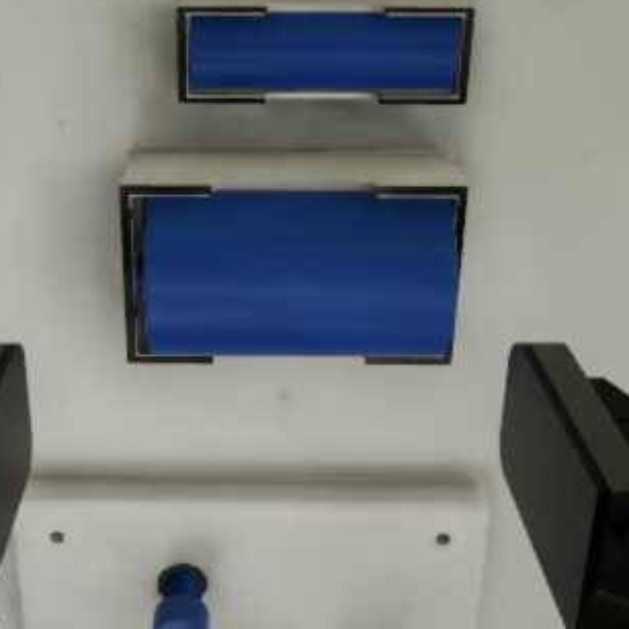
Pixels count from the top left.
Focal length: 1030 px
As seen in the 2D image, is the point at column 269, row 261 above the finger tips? Yes.
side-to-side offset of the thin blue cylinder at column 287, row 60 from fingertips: It's 5 mm to the right.
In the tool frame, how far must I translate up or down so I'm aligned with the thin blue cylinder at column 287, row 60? The TCP, moving up or down in the end effector's frame to center on the thin blue cylinder at column 287, row 60, needs to go 37 mm up.
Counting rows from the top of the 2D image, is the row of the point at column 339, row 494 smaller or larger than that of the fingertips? The row number is larger for the point at column 339, row 494.
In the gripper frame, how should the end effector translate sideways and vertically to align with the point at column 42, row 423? The in-plane displacement from the gripper axis to the point at column 42, row 423 amounts to 50 mm to the left and 52 mm down.
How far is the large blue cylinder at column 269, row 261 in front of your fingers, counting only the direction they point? I'd say 41 mm.
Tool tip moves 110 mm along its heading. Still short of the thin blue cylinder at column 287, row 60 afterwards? no
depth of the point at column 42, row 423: Looks like 239 mm.
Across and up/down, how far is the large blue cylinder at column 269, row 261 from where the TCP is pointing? Jog 2 mm to the right and 3 mm up.
